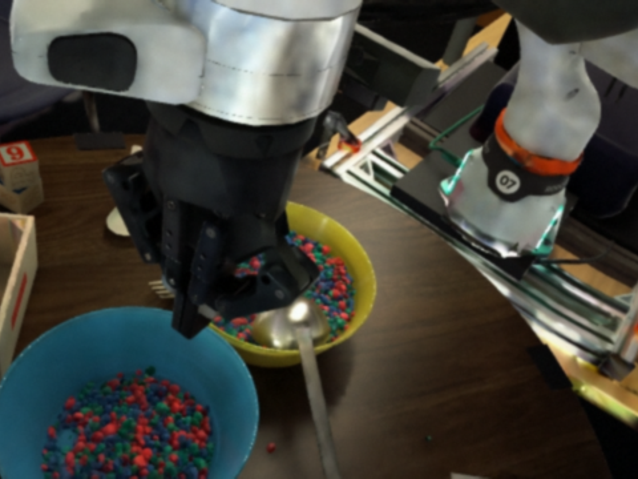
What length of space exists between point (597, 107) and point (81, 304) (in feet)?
2.027

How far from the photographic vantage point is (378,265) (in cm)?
73.0

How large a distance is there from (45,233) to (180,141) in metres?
0.420

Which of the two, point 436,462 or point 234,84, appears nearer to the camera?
point 234,84

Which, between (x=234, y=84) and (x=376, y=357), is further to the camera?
(x=376, y=357)

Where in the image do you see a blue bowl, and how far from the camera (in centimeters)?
(56, 374), 52.3 centimeters

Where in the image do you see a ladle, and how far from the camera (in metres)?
(286, 322), 0.554 metres

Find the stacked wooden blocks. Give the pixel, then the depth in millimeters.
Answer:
[19, 202], 655 millimeters

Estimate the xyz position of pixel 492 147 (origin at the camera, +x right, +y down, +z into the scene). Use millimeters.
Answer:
(225, -120, 887)

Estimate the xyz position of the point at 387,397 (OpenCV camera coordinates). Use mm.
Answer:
(61, 141, 616)

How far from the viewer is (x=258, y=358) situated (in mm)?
571

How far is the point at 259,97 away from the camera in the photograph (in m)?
0.263

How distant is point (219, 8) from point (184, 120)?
0.057 m

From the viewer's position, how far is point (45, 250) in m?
0.647

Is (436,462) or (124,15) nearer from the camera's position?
(124,15)

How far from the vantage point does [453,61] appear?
1.391 meters

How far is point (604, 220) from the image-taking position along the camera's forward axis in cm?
109.2

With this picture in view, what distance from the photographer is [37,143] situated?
0.743 m

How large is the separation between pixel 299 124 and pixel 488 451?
41.5 cm

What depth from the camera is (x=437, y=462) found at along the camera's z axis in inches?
22.90
